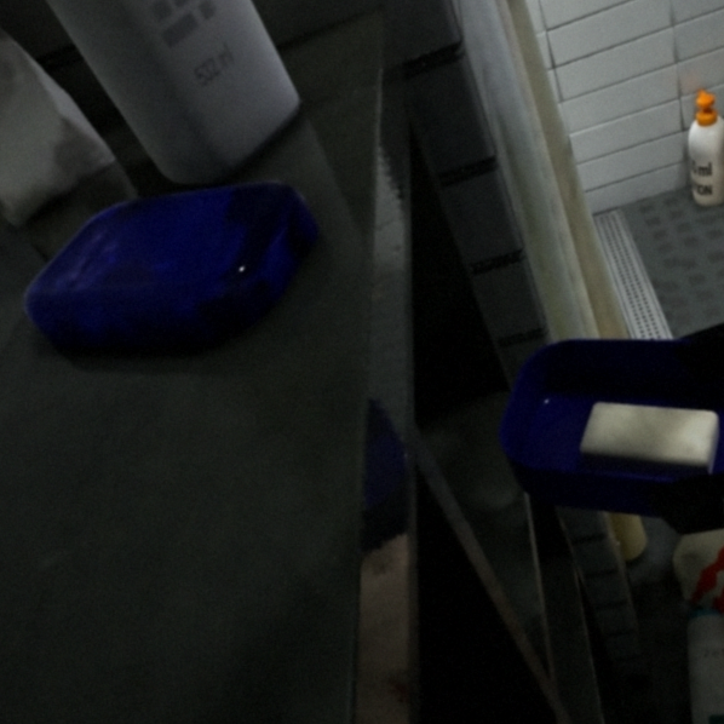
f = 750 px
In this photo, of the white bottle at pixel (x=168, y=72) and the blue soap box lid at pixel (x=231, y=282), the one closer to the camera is the blue soap box lid.
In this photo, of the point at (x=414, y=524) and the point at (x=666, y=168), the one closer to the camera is the point at (x=414, y=524).
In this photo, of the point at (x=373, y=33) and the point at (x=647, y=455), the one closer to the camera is the point at (x=647, y=455).
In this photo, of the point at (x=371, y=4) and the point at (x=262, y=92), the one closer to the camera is the point at (x=262, y=92).
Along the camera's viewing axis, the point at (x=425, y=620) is 33 cm out.
